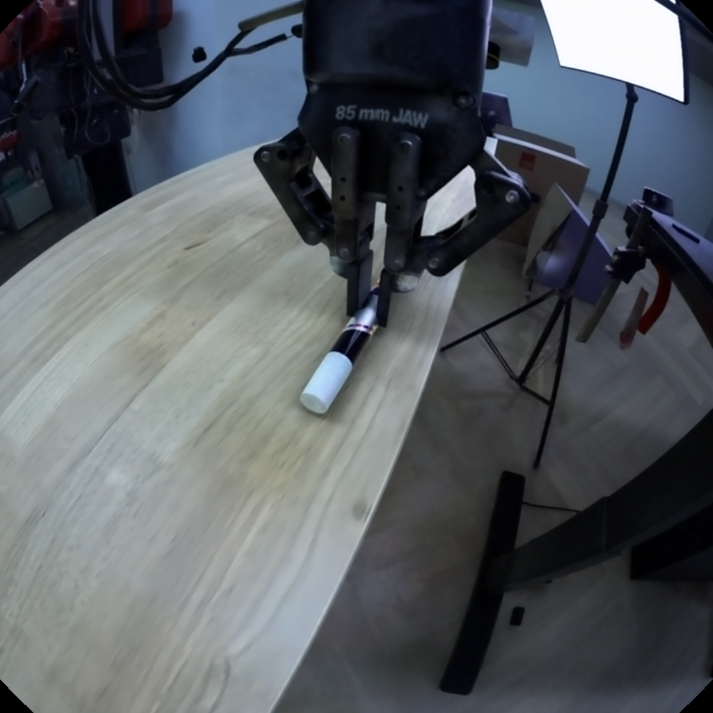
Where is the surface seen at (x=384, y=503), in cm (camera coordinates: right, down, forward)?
(7.0, 37.4, 78.8)

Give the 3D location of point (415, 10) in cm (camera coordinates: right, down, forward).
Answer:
(1.8, -10.7, 6.1)

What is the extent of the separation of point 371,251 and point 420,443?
32.13 inches

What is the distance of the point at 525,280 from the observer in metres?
1.568

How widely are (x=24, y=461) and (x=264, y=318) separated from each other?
18.0 cm

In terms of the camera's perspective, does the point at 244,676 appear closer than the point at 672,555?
Yes

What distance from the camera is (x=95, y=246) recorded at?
28.9 cm

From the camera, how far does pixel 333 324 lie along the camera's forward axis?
0.659ft

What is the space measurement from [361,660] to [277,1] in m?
2.563

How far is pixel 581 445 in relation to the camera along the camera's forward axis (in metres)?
0.899

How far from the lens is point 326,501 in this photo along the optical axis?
126 mm

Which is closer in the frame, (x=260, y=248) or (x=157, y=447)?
(x=157, y=447)

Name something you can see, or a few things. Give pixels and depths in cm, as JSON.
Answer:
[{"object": "black tripod stand", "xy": [567, 290], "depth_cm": 73.9}]

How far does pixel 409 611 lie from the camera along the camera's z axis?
59.4cm

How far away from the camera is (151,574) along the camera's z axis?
9.5cm

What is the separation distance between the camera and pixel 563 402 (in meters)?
1.026

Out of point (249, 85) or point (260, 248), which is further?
point (249, 85)

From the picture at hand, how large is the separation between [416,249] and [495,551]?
796 mm
